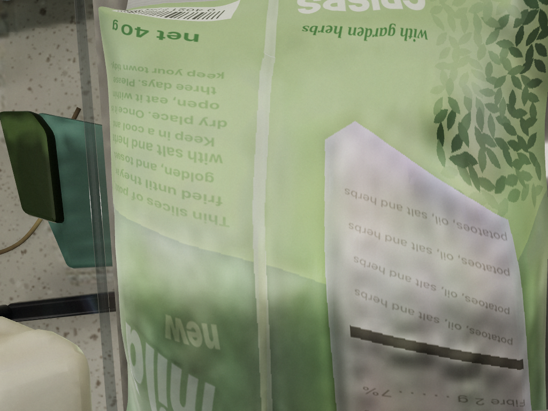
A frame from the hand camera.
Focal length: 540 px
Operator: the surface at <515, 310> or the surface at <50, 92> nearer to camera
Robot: The surface at <515, 310>
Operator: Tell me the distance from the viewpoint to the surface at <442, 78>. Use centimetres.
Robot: 13.6 cm
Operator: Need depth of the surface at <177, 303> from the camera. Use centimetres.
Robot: 13.8 cm
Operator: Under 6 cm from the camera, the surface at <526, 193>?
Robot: No
